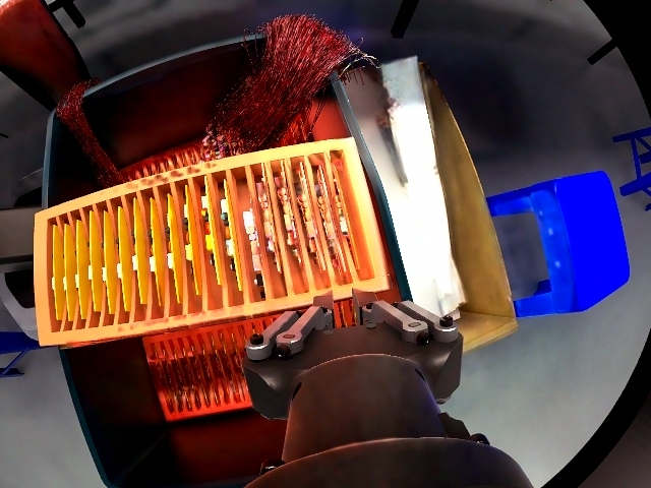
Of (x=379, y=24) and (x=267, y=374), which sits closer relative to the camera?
(x=267, y=374)

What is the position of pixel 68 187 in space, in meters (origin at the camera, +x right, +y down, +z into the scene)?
(-0.361, -0.079, 0.326)

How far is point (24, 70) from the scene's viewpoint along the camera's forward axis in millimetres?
263

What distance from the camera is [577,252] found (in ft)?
1.68

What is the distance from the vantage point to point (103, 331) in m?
0.23

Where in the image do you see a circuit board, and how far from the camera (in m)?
(343,222), 0.283 m

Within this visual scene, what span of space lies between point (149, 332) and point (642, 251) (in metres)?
2.10

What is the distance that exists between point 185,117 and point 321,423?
0.52 m

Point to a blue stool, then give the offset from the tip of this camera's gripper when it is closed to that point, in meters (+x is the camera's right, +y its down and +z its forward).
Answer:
(579, 228), offset (0.544, -0.071, 0.286)

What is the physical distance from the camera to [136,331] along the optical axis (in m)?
0.24

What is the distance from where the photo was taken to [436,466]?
0.04 metres

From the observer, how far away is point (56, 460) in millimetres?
709

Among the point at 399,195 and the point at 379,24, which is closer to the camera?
the point at 399,195

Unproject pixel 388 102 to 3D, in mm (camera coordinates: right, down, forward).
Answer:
(139, -316, 632)

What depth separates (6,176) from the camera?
0.83 m

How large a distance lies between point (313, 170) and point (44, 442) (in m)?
1.53

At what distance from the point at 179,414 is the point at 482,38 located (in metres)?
1.75

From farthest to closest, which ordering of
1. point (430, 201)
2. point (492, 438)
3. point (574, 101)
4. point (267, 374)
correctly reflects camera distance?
point (574, 101)
point (492, 438)
point (430, 201)
point (267, 374)

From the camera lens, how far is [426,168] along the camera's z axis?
666 millimetres
